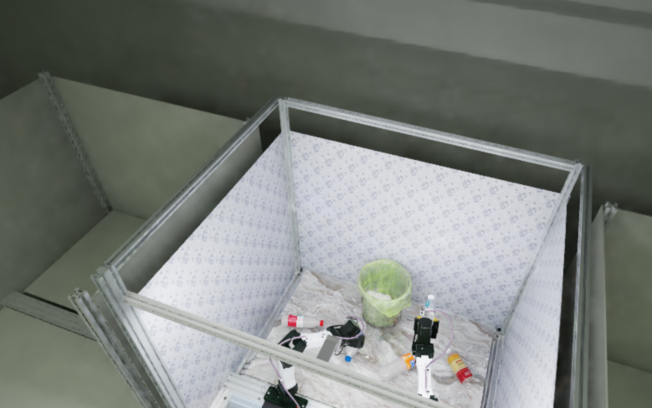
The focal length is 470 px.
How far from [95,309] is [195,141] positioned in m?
1.136

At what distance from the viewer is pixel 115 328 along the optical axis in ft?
5.383

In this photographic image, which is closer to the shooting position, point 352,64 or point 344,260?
point 344,260

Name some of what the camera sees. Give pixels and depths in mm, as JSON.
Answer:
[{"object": "plastic bottle", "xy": [454, 364], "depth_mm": 2214}, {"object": "green container", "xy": [386, 279], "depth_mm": 2477}]

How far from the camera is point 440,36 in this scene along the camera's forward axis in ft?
8.962

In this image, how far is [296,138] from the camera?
2.179 m

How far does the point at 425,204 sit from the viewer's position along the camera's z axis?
6.948 feet

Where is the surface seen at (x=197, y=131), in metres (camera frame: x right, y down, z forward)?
(-0.634, -0.357, 2.417)

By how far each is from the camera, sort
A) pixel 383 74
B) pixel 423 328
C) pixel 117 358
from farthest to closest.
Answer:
pixel 383 74
pixel 423 328
pixel 117 358

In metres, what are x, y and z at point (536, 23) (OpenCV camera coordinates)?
(1.125, -0.966, 2.471)

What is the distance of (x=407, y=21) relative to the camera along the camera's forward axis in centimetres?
276.1

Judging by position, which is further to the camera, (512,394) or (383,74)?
(383,74)

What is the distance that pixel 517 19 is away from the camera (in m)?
2.500

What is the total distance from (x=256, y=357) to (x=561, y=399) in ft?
4.608

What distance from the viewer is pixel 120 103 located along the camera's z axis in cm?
250.9

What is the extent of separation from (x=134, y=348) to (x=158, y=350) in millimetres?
117

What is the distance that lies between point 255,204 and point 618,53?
79.93 inches

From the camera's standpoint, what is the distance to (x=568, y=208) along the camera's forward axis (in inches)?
121.09
